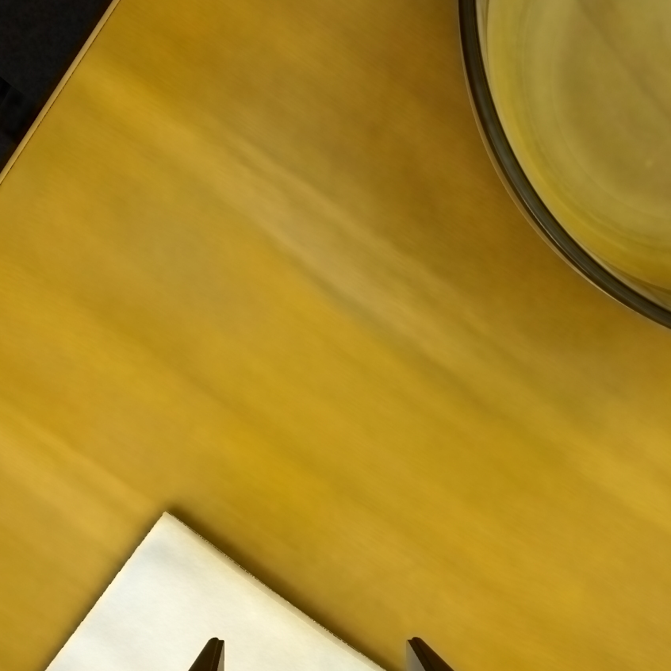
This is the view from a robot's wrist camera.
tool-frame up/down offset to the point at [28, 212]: Up: 0.126 metres
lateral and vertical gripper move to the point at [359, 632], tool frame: Right: 0.026 metres, down: 0.038 metres
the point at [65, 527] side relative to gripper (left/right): Left
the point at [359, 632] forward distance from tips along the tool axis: 0.106 metres
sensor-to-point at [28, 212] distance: 0.186 metres
